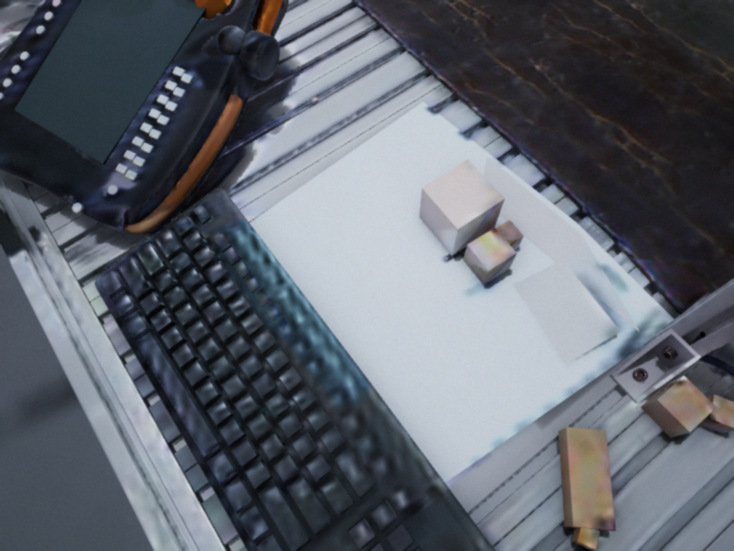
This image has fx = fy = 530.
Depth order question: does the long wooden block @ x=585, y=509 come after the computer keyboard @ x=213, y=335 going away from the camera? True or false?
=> False
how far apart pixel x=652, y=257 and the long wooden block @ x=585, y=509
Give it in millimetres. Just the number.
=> 226
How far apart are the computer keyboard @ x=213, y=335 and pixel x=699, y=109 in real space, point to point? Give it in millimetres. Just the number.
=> 517
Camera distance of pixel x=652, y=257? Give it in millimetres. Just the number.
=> 468
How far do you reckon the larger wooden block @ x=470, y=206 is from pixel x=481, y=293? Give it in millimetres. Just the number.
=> 77
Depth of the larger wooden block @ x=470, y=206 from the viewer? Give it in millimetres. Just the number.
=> 444
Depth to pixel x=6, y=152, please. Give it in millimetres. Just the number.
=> 486
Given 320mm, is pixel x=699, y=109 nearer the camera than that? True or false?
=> False
